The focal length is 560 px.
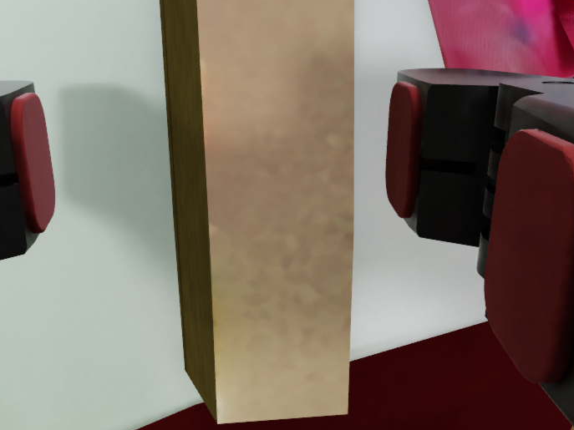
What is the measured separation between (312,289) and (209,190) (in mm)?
46

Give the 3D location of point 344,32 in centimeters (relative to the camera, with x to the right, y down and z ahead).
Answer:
(1.7, -5.5, 17.2)

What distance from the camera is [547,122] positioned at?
0.082m

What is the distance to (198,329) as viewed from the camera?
200mm

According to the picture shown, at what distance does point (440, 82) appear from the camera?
13.5cm

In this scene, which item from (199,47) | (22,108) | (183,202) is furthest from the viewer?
(183,202)

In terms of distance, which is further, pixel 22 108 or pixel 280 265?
pixel 280 265

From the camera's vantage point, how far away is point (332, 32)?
17.2 centimetres

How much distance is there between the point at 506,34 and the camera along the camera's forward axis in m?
0.189

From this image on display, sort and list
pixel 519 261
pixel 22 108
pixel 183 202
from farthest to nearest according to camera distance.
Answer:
pixel 183 202, pixel 22 108, pixel 519 261

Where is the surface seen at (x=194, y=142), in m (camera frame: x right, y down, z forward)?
(-0.030, -0.024, 0.182)

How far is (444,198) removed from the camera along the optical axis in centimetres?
13.8

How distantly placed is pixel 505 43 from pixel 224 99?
0.096m

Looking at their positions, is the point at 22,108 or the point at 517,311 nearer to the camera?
the point at 517,311

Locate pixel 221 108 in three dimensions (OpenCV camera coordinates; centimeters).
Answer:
(-2.0, -3.2, 17.0)

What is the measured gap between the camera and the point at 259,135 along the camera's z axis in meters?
0.172

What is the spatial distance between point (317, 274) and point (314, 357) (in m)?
0.029

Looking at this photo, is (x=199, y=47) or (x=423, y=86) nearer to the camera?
(x=423, y=86)

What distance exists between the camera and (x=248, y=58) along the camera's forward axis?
0.169 meters

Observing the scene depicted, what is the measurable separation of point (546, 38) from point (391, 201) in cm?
7.2

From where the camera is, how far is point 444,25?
22.2cm

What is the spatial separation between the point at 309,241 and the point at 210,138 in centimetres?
4.5
